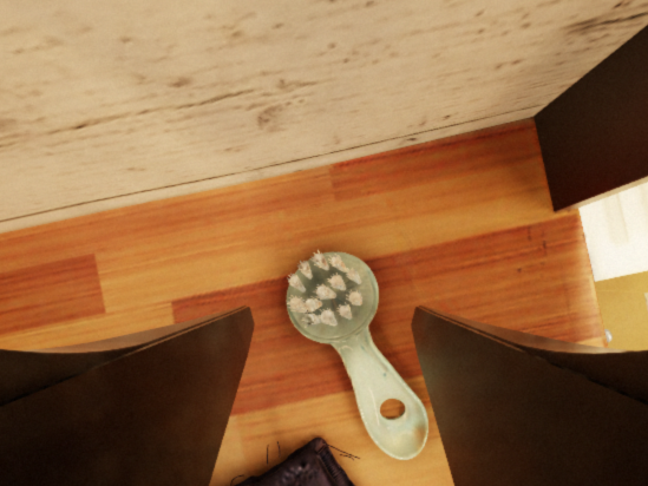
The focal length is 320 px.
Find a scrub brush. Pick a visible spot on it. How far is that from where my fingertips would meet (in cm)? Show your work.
Where the fingertips would meet: at (332, 315), depth ~ 12.3 cm
Scrub brush: at (335, 294), depth ~ 13.6 cm
Ahead = object depth - fingertip depth = 13.6 - 12.3 = 1.3 cm
Right of the fingertips ~ 0.1 cm
Down from the fingertips ~ -0.7 cm
Straight-line distance = sqrt(ahead**2 + right**2 + down**2) = sqrt(1.3**2 + 0.1**2 + (-0.7)**2) = 1.5 cm
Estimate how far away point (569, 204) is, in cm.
14.2
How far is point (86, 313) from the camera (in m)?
0.151
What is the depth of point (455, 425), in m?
0.085
